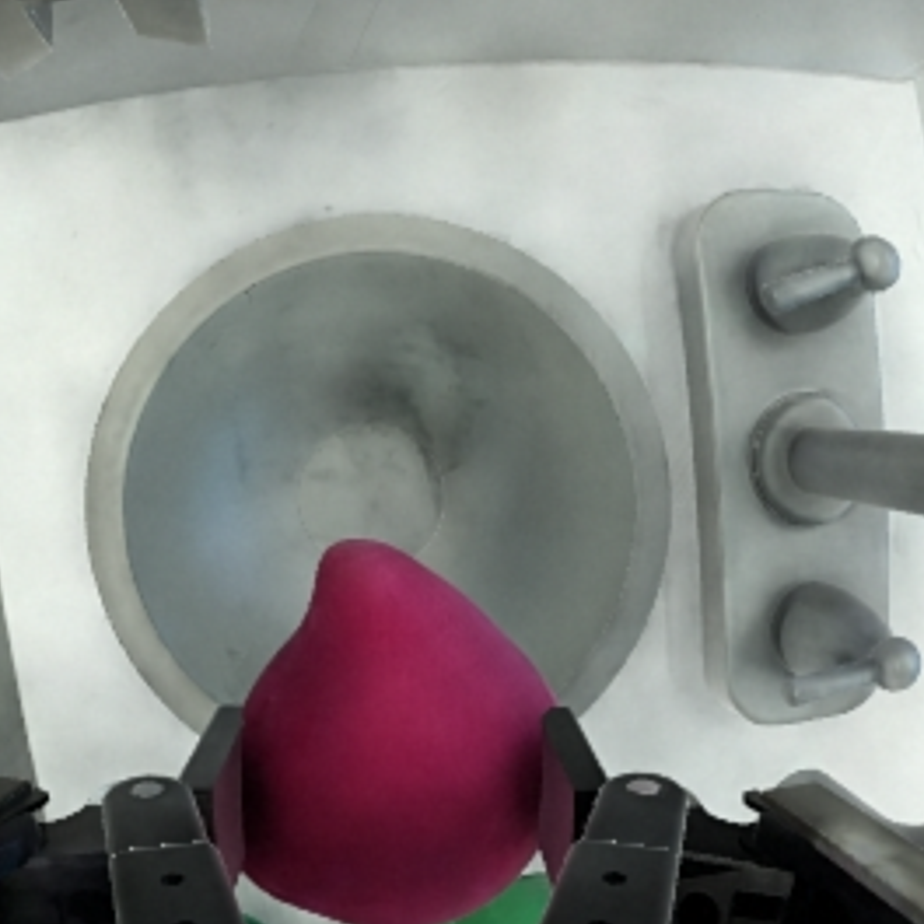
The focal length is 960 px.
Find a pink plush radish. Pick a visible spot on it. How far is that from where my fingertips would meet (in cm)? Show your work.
Where the fingertips would meet: pixel (395, 757), depth ≈ 16.7 cm
Pink plush radish: pixel (397, 796), depth ≈ 14.0 cm
Forward = object depth − fingertip depth = 14.0 − 16.7 = -2.7 cm
Right of the fingertips ≈ 0.0 cm
Down from the fingertips ≈ 0.1 cm
Total distance = √(forward² + right² + down²) = √((-2.7)² + 0.0² + 0.1²) = 2.7 cm
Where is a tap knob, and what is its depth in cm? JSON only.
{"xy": [817, 617], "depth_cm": 24.1}
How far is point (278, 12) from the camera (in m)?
0.196
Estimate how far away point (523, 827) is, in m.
0.153
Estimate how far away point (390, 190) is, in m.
0.248
